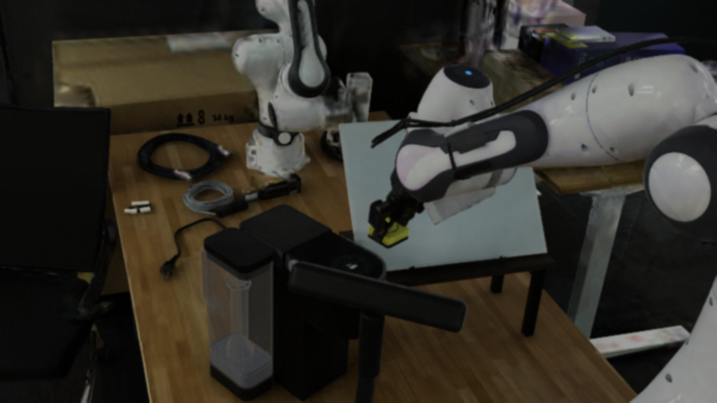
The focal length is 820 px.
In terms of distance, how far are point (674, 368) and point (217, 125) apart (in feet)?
6.419

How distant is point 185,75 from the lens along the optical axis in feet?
8.832

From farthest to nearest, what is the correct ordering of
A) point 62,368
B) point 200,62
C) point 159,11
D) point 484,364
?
point 159,11 > point 200,62 > point 62,368 > point 484,364

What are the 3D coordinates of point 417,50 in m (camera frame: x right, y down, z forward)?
(0.232, -0.591, 3.216)

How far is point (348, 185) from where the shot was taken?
1.587 m

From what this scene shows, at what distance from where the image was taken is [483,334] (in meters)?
1.750

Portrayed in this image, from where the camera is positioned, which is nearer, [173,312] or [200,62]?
[173,312]

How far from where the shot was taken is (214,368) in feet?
5.150

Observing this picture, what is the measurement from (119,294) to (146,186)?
30.32 inches

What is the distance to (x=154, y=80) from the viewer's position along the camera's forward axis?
2.647 m

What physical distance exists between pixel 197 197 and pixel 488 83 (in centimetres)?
122.0

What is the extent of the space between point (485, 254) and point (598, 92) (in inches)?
30.08

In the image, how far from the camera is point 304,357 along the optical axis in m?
1.490

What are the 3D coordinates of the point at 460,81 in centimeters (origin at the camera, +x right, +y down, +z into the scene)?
(14.1, -16.5, 113.1)

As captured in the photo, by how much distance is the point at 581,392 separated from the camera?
5.279 feet

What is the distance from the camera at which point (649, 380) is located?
275.9cm

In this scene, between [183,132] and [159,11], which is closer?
[183,132]

